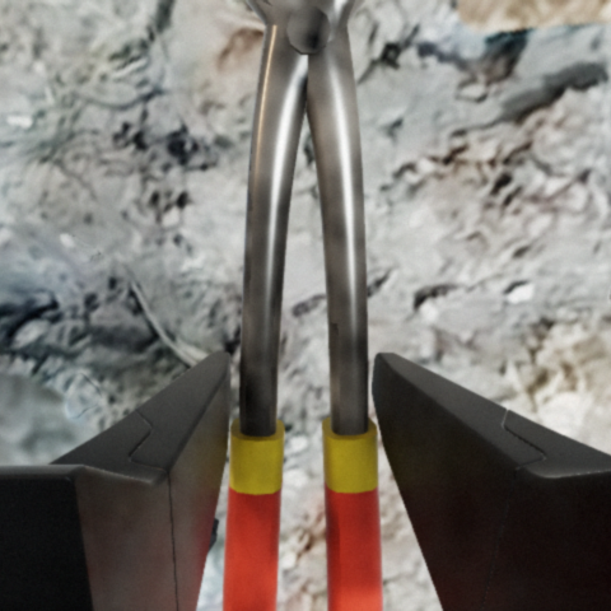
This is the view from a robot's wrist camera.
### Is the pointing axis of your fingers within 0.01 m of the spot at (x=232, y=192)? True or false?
False.

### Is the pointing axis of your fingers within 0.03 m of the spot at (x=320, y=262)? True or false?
False.

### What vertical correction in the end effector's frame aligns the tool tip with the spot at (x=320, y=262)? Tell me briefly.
Move the gripper 0.039 m down.

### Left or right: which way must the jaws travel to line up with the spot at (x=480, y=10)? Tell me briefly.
The spot at (x=480, y=10) is positioned to the gripper's right.

